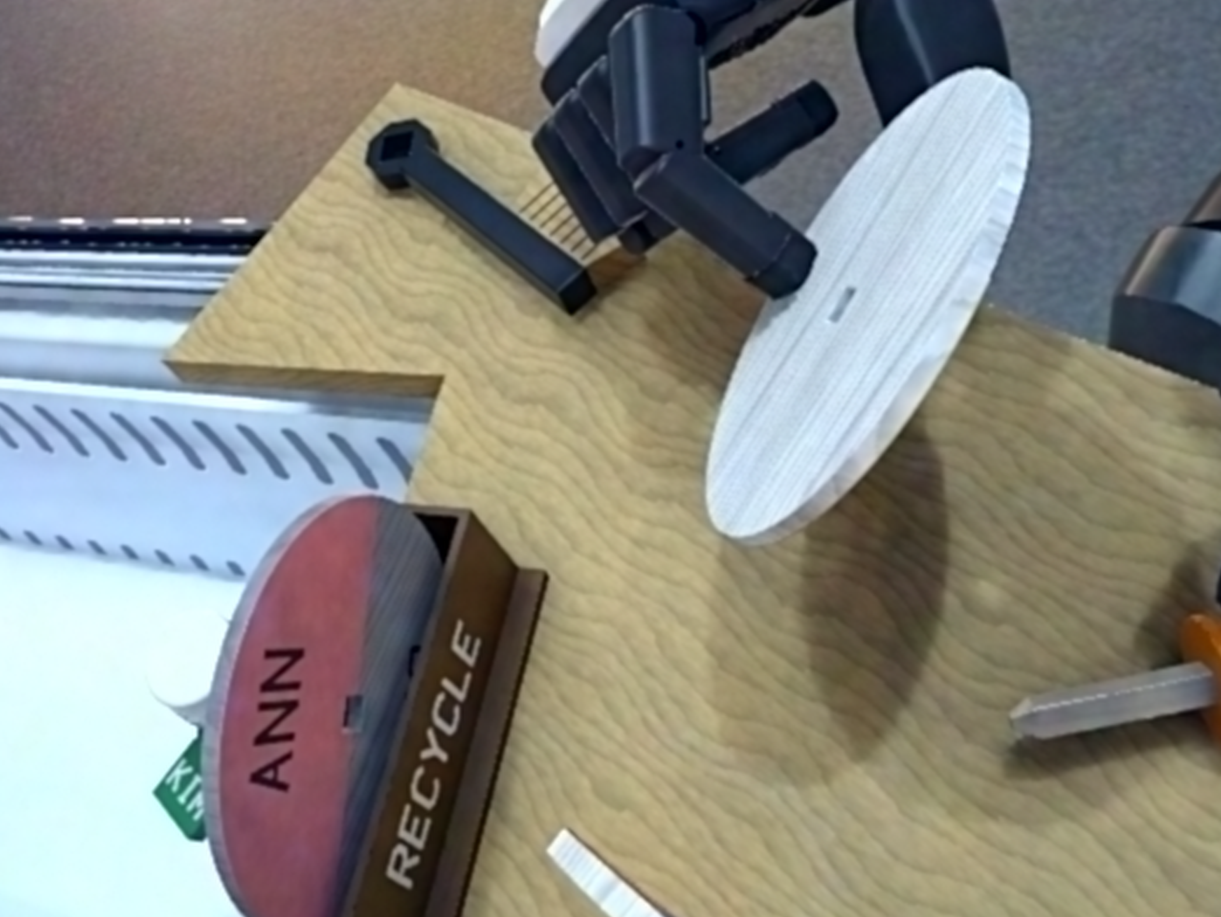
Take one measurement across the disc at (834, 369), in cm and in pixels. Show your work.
Physical size ≈ 11.4 cm
Endpoints: (735, 540), (1003, 79)
Apparent size = √((1003 − 735)² + (540 − 79)²) = 533 px
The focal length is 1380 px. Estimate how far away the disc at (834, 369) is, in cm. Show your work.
Depth = focal length × physical size ÷ apparent size = 1380 × 11.4 ÷ 533 = 29.5 cm
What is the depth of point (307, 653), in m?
0.342
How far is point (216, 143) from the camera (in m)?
1.994
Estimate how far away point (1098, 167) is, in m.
1.431
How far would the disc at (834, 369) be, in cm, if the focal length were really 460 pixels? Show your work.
Depth = focal length × physical size ÷ apparent size = 460 × 11.4 ÷ 533 = 9.8 cm
